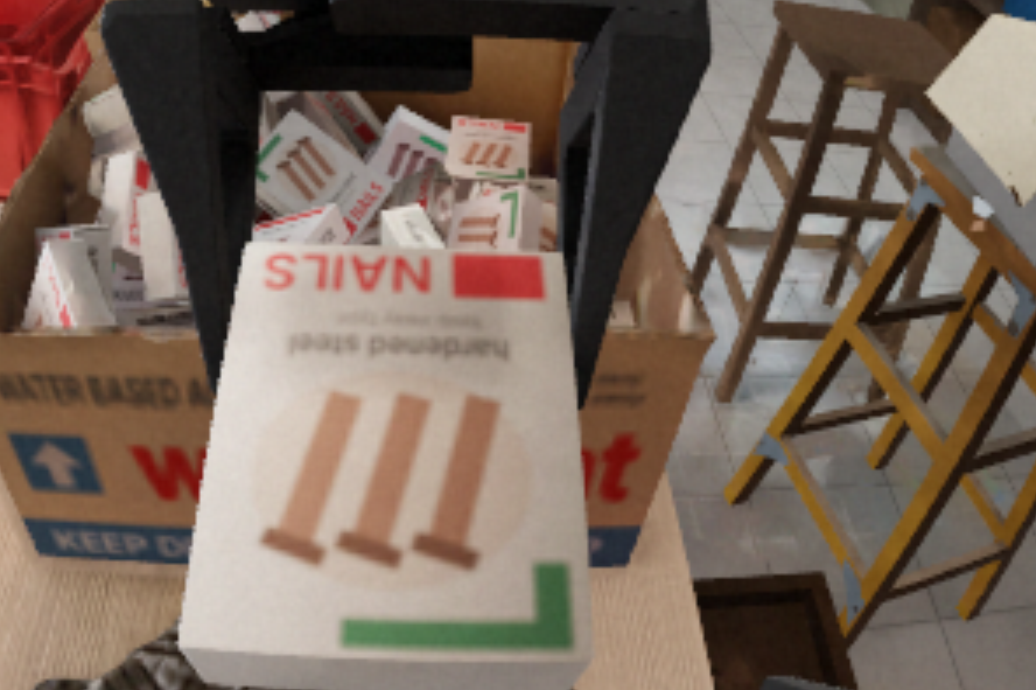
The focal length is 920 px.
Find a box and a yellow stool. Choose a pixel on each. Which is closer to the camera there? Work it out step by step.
Box: pixel (351, 439), depth ≈ 16.3 cm
Yellow stool: pixel (862, 583), depth ≈ 119.4 cm
Compare the depths: 16.3 < 119.4
Answer: box
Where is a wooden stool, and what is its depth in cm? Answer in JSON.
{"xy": [852, 54], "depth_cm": 134.6}
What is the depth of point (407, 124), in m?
0.758
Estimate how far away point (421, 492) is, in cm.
15.6
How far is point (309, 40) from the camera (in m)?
0.203
